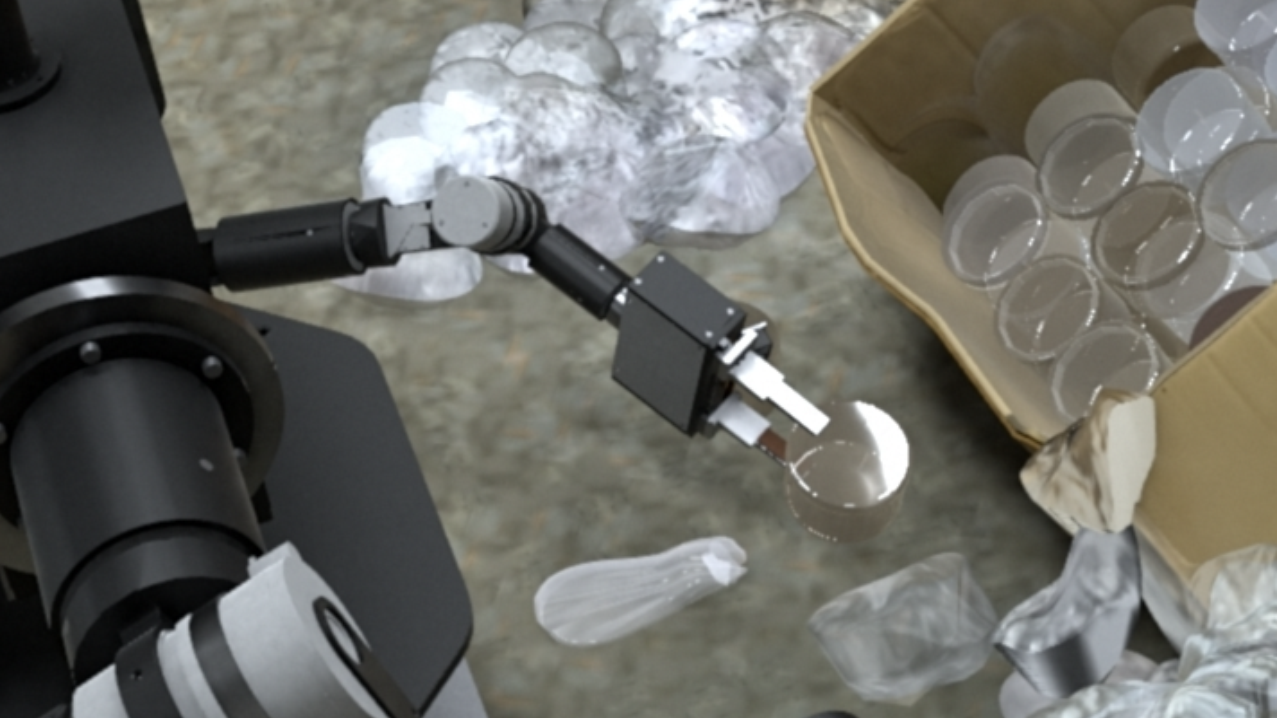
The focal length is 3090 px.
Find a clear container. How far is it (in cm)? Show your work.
Pixel: (863, 453)
Edge pixels: (844, 543), (852, 398)
Span in the image = √((852 − 844)² + (543 − 398)²) = 145 px
Physical span ≈ 10.9 cm
Depth = focal length × physical span ÷ span in the image = 3090 × 10.9 ÷ 145 = 232.3 cm
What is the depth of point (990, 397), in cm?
223.7
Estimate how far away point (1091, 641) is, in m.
2.067
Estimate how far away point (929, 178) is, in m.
2.582
